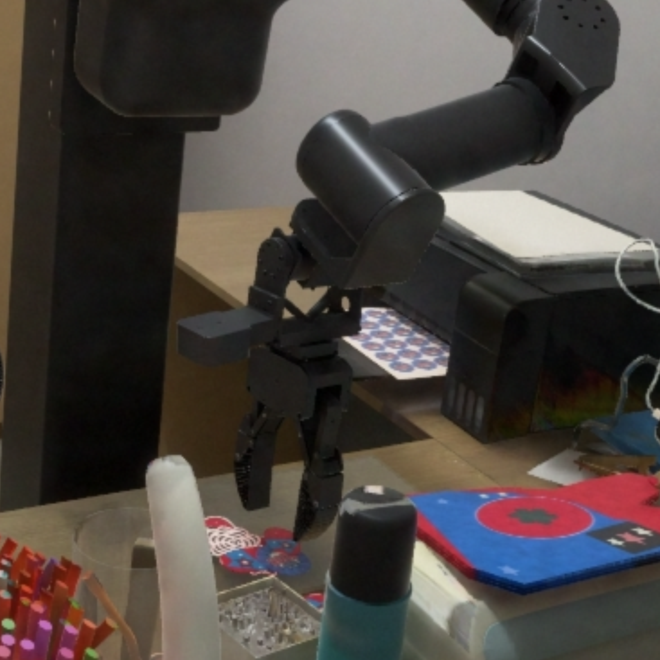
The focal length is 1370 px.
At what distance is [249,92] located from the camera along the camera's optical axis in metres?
1.369

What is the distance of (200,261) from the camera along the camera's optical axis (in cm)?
205.4

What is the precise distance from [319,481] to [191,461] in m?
1.284

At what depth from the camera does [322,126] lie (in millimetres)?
1122

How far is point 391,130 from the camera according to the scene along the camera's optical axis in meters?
1.125

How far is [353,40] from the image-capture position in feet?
8.054

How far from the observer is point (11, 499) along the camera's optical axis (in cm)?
169.8

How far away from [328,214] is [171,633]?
1.359 ft

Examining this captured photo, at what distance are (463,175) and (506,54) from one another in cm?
100.8

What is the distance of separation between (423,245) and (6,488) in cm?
80.0

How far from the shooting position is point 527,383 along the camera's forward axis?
5.120 feet

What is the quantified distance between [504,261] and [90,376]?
1.629 ft

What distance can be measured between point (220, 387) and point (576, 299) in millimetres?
1001

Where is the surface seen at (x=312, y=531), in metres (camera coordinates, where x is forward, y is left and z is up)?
(1.213, 0.016, -0.174)

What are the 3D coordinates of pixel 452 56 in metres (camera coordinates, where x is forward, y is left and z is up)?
(2.223, -0.201, 0.448)

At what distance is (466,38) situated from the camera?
218.7 centimetres

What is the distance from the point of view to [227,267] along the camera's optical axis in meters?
2.045

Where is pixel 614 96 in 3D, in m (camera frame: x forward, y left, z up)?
(1.932, -0.401, 0.331)
